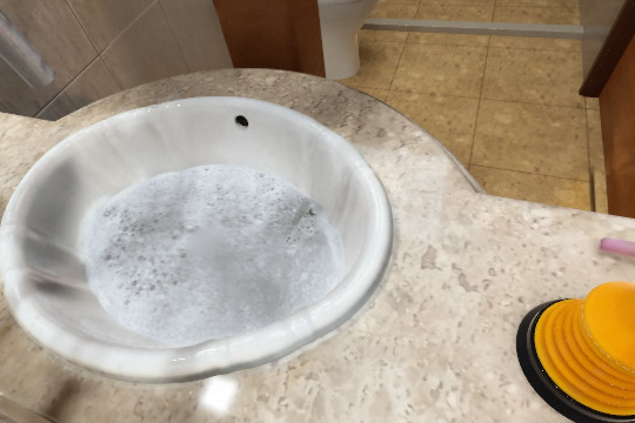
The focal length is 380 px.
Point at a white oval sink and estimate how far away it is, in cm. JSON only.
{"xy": [59, 195], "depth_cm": 53.2}
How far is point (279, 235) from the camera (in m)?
0.505
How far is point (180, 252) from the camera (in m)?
0.513
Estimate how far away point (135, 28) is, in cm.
126.9
